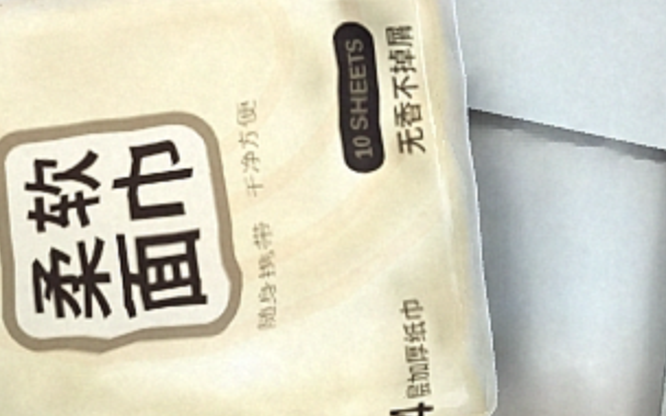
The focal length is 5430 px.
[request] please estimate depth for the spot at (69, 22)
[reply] ~57.2 centimetres.
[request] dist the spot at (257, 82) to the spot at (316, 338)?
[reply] ~2.8 centimetres.
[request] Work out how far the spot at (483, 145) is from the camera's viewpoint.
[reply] ~60.7 centimetres.
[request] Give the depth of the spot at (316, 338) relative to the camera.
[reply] ~57.0 centimetres.
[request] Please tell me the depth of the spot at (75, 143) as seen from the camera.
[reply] ~56.9 centimetres.
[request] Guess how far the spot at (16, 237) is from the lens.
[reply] ~56.8 centimetres.
